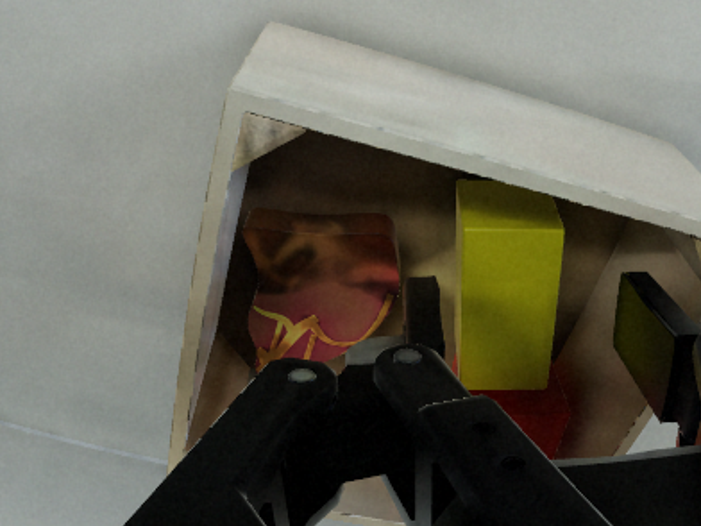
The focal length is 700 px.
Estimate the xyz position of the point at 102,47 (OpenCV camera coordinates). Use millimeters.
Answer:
(-77, -64, 197)

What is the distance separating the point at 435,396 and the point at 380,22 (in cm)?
12.0

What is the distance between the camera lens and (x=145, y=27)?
193 millimetres

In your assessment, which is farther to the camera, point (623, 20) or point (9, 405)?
point (9, 405)

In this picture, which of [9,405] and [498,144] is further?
[9,405]

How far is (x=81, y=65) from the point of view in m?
0.20

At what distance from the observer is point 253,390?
0.11 meters

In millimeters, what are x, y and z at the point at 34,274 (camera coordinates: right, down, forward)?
(-120, 7, 246)

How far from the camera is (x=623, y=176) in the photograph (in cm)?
16.0

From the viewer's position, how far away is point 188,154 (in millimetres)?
216

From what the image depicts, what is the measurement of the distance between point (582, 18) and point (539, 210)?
58 mm

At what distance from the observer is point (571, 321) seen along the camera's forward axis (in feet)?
0.79

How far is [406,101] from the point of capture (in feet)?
0.53

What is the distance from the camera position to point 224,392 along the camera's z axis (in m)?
0.23

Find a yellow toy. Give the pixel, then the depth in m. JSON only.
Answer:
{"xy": [517, 222], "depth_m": 0.188}

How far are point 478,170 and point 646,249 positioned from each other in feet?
0.28
